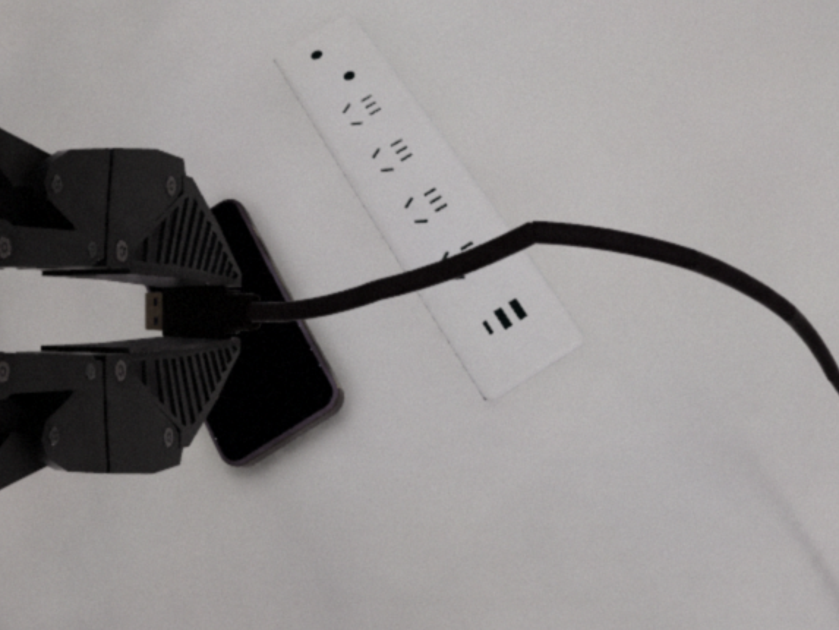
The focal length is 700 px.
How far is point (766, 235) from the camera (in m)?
0.382
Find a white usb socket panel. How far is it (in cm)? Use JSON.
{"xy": [437, 204], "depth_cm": 40.3}
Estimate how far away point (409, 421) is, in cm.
37.4
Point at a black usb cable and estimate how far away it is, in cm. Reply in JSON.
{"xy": [295, 311], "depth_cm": 17.5}
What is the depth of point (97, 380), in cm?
12.2
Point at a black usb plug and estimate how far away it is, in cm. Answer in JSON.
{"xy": [213, 309], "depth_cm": 18.7}
